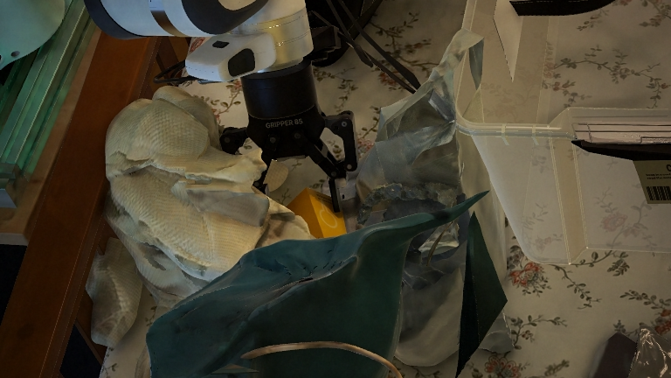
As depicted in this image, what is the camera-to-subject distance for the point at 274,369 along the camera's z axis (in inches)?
47.32

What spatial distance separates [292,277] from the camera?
122.2 centimetres

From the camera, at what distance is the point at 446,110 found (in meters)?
1.281

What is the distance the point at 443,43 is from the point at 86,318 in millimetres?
535

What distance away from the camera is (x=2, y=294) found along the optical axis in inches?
91.93

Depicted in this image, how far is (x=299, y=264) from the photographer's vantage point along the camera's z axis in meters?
1.243

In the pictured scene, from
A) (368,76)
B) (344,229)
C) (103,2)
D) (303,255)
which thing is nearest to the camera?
(303,255)

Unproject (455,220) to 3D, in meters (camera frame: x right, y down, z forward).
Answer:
(0.108, 0.028, 1.299)

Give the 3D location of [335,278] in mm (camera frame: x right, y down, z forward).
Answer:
(0, 74, 1197)

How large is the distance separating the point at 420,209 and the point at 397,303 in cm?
11.6

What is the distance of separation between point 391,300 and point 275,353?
127 mm

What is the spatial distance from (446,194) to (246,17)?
262 millimetres

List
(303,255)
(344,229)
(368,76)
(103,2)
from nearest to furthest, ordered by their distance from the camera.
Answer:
(303,255) < (103,2) < (344,229) < (368,76)

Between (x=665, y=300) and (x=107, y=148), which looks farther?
(x=107, y=148)

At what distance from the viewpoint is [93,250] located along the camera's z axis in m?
1.568

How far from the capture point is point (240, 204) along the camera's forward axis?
4.664ft

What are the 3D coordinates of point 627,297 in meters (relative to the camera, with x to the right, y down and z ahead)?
(0.297, 0.110, 1.474)

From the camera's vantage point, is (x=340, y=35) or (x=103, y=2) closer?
(x=103, y=2)

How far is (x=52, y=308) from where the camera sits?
1.454 metres

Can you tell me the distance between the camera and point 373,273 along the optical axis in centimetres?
124.6

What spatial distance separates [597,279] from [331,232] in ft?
0.912

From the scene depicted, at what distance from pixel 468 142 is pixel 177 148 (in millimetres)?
311
